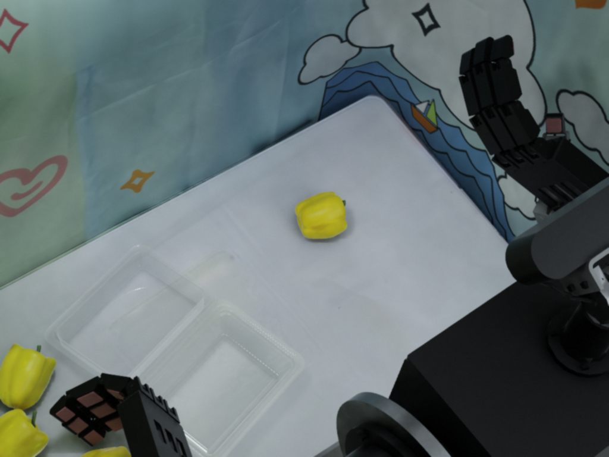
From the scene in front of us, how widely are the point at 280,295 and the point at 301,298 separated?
34 millimetres

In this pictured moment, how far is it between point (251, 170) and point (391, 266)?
0.291 meters

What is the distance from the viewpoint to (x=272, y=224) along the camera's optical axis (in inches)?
86.44

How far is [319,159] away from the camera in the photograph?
2.274m

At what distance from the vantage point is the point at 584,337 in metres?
1.186

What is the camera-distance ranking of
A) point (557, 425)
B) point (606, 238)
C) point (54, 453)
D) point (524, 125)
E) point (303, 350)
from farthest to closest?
point (303, 350) > point (54, 453) > point (524, 125) > point (557, 425) > point (606, 238)

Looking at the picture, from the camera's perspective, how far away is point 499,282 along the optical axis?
218.7cm

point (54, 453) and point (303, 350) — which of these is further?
point (303, 350)

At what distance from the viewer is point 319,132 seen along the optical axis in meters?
2.304

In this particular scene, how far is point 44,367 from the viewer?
6.421ft

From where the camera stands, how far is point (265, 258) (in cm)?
216.0

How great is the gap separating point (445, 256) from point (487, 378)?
3.294 feet

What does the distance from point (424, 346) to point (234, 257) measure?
97.0 cm

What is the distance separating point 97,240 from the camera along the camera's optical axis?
214.2cm

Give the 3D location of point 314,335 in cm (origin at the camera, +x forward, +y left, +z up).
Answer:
(209.7, -1.6, -17.0)

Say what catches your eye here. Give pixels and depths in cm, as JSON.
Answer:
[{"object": "yellow pepper", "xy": [16, 379], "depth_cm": 193.5}]

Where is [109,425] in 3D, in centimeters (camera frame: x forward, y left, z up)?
(191.6, 28.3, -28.6)

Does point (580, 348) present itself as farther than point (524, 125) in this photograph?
No
